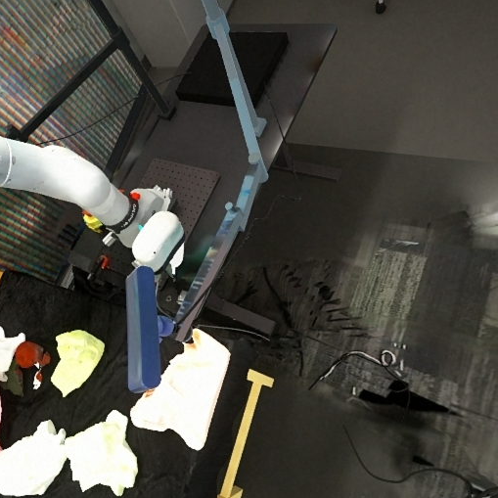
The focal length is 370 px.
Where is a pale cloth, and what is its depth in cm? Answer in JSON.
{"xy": [205, 375], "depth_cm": 93.8}
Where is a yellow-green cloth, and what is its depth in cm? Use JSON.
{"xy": [80, 348], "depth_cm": 107.6}
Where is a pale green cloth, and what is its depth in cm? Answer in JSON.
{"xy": [107, 449], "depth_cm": 92.9}
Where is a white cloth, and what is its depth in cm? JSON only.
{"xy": [47, 455], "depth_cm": 99.4}
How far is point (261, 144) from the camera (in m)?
1.280
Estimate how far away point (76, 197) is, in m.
0.905
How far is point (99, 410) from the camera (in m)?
1.040
